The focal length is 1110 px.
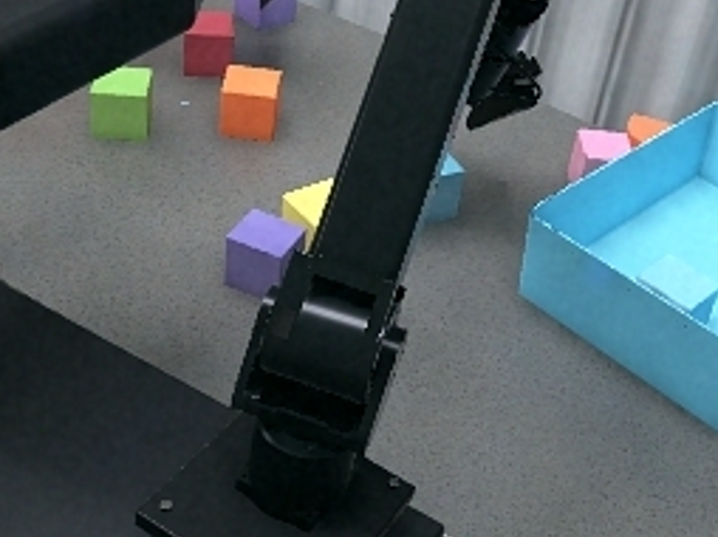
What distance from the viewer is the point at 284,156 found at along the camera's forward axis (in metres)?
1.19

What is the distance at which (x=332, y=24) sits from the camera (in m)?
1.43

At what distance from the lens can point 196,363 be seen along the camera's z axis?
942 millimetres

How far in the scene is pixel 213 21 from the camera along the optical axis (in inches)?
50.56

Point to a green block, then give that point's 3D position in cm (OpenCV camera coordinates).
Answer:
[117,103], at (-24.6, -17.0, 114.9)

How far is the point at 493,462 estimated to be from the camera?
34.99 inches

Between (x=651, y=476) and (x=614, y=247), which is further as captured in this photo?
(x=614, y=247)

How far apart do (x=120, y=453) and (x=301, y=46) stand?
0.75 metres

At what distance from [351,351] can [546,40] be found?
833mm

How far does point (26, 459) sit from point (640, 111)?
830mm

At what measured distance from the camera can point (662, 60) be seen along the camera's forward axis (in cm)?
122.9

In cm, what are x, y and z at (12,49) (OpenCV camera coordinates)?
(-16.6, -10.6, 54.3)

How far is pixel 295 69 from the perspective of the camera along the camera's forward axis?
4.365 ft

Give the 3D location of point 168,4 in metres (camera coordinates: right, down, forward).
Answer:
(-0.107, -0.150, 0.630)

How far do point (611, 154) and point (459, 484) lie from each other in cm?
44.5

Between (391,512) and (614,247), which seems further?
(614,247)

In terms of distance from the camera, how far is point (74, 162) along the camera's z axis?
3.742 ft

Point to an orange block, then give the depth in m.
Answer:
(247, 114), 1.183 m
